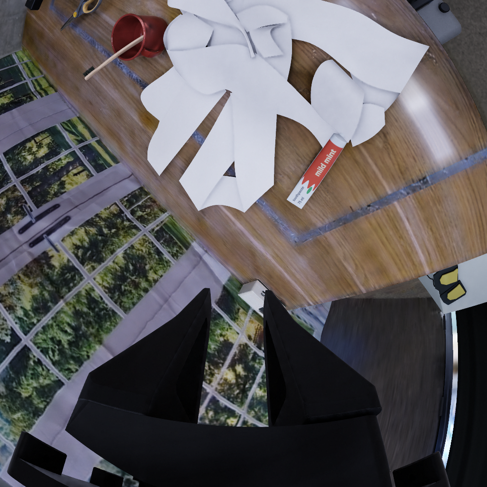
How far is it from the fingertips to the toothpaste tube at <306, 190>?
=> Approx. 37.5 centimeters
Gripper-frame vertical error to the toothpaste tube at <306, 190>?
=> 5.7 centimeters down
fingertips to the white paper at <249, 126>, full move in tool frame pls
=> 0.7 centimeters to the right / 5.8 centimeters up / 36.6 centimeters forward
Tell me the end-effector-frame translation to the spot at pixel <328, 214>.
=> 16.9 centimeters to the right / 10.7 centimeters down / 35.1 centimeters forward
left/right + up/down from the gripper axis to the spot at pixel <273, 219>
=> 6.2 centimeters to the right / 14.6 centimeters down
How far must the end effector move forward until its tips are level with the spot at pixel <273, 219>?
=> Approx. 40.9 centimeters
